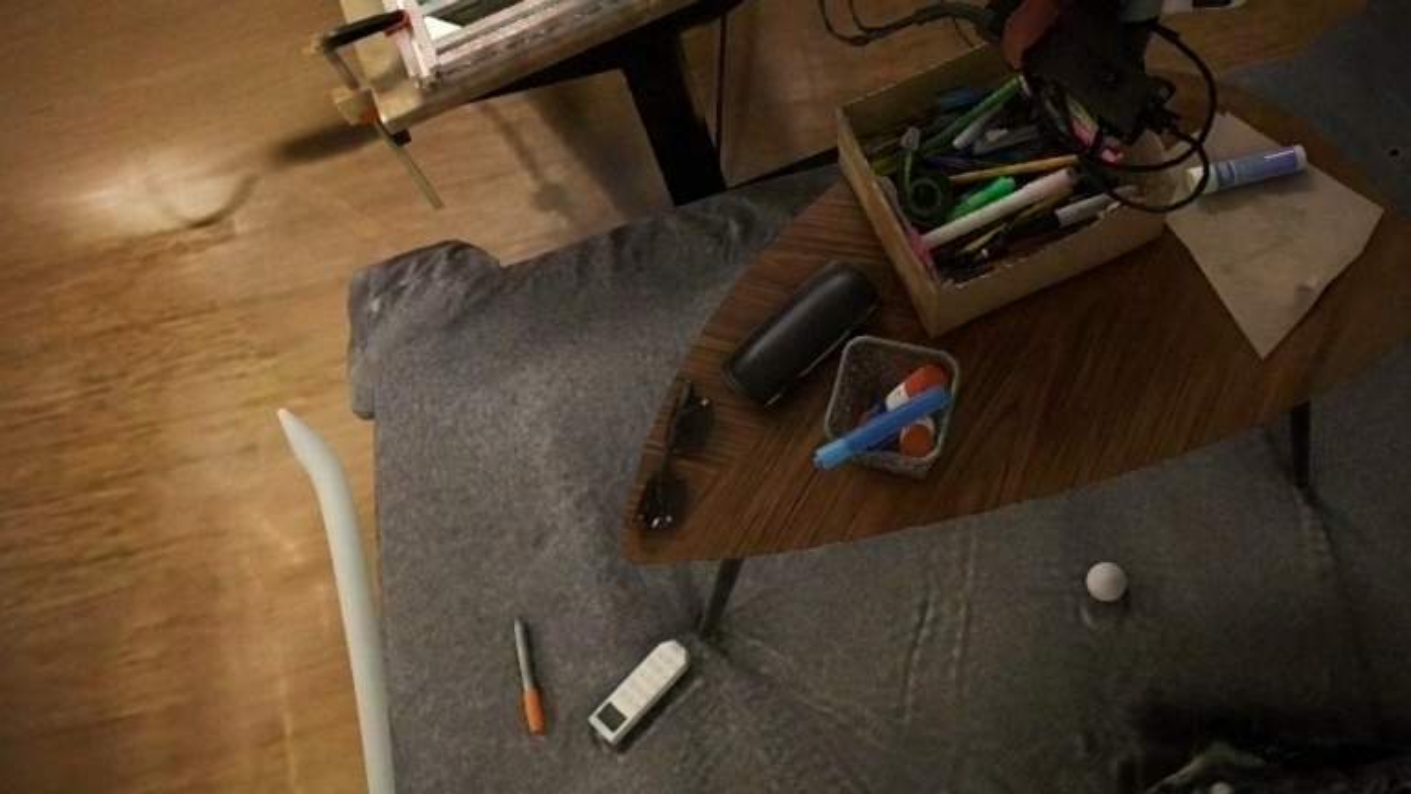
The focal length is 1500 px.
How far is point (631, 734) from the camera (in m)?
1.75
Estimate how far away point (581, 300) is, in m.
1.97
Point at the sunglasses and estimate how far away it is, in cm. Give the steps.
Pixel: (673, 495)
Endpoints: (651, 529), (700, 395)
Size in pixels = √((700 − 651)² + (529 − 395)²) = 143 px
Real size ≈ 13.2 cm
Distance from the camera = focal length × real size ÷ size in pixels = 1500 × 13.2 ÷ 143 = 138.5 cm
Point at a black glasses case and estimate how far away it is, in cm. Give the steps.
Pixel: (801, 337)
Endpoints: (734, 391), (865, 272)
Size in pixels = √((865 − 734)² + (391 − 272)²) = 177 px
Real size ≈ 16.0 cm
Distance from the camera = focal length × real size ÷ size in pixels = 1500 × 16.0 ÷ 177 = 135.6 cm
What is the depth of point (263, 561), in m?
2.39
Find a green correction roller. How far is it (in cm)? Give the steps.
Pixel: (915, 181)
Endpoints: (925, 160), (925, 223)
Size in pixels = 223 − 160 = 63 px
Real size ≈ 5.7 cm
Distance from the camera = focal length × real size ÷ size in pixels = 1500 × 5.7 ÷ 63 = 135.7 cm
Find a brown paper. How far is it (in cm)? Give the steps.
Pixel: (1242, 247)
Endpoints: (1213, 286), (1352, 189)
Size in pixels = √((1352 − 1213)² + (286 − 189)²) = 169 px
Real size ≈ 15.6 cm
Distance from the camera = focal length × real size ÷ size in pixels = 1500 × 15.6 ÷ 169 = 138.5 cm
